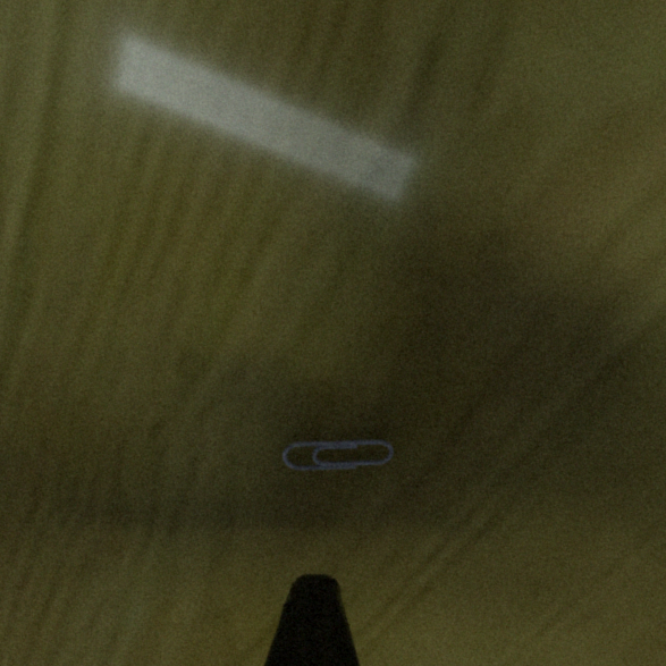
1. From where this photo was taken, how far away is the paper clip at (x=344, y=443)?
The camera is 122 millimetres from the paper clip at (x=344, y=443).
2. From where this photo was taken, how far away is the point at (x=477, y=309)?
The camera is 109 millimetres from the point at (x=477, y=309).
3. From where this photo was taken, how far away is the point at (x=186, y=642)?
The camera is 160 millimetres from the point at (x=186, y=642).
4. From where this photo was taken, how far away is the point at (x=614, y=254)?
The camera is 104 millimetres from the point at (x=614, y=254).
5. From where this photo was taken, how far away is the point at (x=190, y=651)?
The camera is 163 millimetres from the point at (x=190, y=651).
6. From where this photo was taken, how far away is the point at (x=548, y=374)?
The camera is 117 millimetres from the point at (x=548, y=374).
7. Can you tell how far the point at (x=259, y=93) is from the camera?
88 millimetres, roughly.
